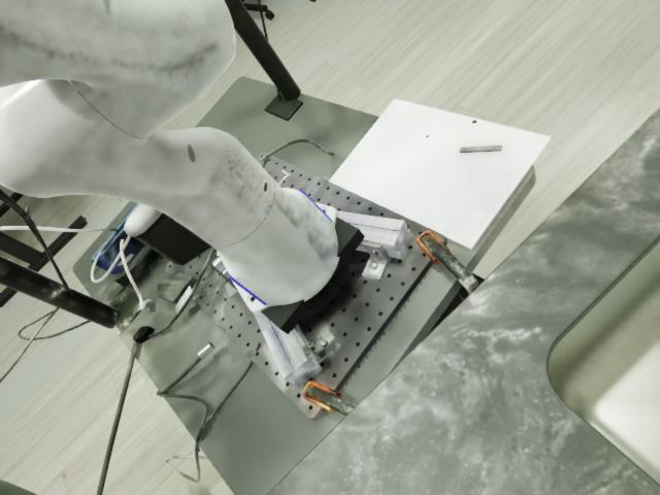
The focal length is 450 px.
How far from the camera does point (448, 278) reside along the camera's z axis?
60.0 cm

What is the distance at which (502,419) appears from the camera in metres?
0.385

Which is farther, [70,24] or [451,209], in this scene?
[451,209]

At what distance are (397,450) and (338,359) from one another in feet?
0.652

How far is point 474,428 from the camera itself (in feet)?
1.284

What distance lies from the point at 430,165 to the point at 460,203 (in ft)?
0.306

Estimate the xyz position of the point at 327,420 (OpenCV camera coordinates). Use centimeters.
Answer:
(-0.3, 22.3, 58.0)

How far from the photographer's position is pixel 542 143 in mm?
630

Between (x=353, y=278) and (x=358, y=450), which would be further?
(x=353, y=278)

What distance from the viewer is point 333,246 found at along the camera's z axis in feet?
1.990

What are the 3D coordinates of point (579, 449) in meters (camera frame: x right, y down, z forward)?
(0.194, 0.157, 0.351)

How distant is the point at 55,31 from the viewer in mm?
277

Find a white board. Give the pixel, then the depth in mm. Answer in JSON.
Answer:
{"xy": [405, 159], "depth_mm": 733}

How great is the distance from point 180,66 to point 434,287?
40.8 cm

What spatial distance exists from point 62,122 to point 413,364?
0.373 metres

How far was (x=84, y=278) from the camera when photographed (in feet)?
3.294

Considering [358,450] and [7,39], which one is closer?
[7,39]

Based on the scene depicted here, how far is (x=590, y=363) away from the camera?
488 mm
